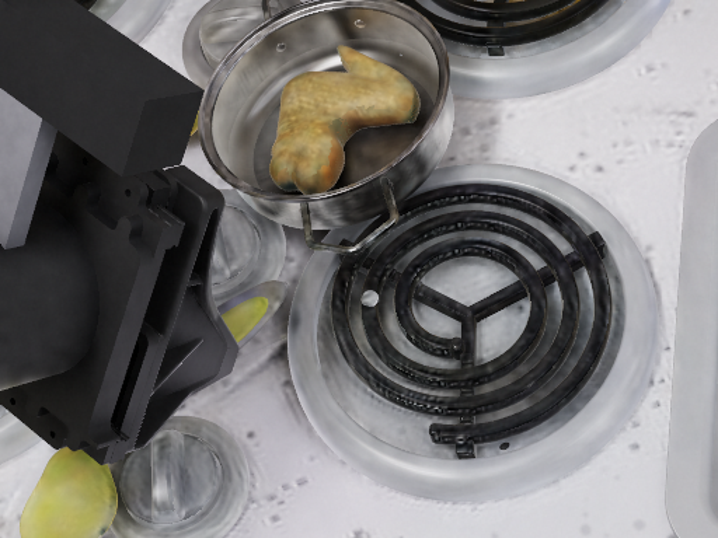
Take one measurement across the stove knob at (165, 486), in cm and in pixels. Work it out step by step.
True span ≈ 3.6 cm
Edge pixels: (134, 518), (207, 446)
Span in pixels = √((207 - 134)² + (518 - 446)²) = 103 px
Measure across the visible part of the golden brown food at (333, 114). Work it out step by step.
True span ≈ 6.2 cm
Edge pixels: (269, 166), (392, 68)
Span in pixels = √((392 - 269)² + (166 - 68)²) = 157 px
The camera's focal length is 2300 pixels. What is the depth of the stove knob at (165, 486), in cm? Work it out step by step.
Depth = focal length × true span / span in pixels = 2300 × 3.6 / 103 = 80.4 cm
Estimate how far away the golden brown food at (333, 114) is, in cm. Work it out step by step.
Depth = focal length × true span / span in pixels = 2300 × 6.2 / 157 = 90.8 cm
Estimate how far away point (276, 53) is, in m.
0.89
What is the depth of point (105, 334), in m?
0.72
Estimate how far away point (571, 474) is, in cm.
80.1
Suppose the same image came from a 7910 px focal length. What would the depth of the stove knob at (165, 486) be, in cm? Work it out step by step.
Depth = focal length × true span / span in pixels = 7910 × 3.6 / 103 = 276.5 cm
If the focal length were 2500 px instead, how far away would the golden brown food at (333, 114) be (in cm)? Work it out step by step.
Depth = focal length × true span / span in pixels = 2500 × 6.2 / 157 = 98.7 cm
